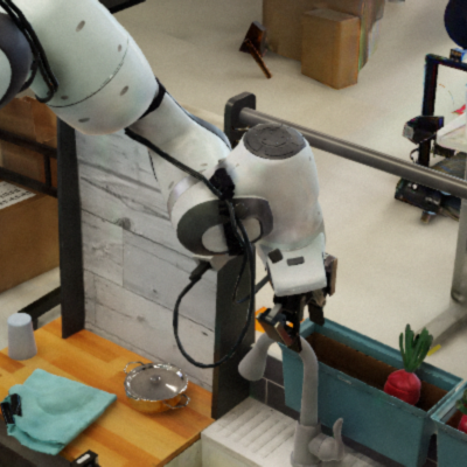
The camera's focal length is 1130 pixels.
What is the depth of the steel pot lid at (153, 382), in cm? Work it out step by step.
Actual span: about 9.9 cm
Edge pixels: (124, 382), (187, 382)
Span in pixels = 187 - 124 = 63 px
Depth = focal length * actual span / span in pixels = 1130 * 9.9 / 63 = 177.6 cm
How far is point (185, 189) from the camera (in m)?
1.290
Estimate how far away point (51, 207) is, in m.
3.111
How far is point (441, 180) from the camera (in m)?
1.372
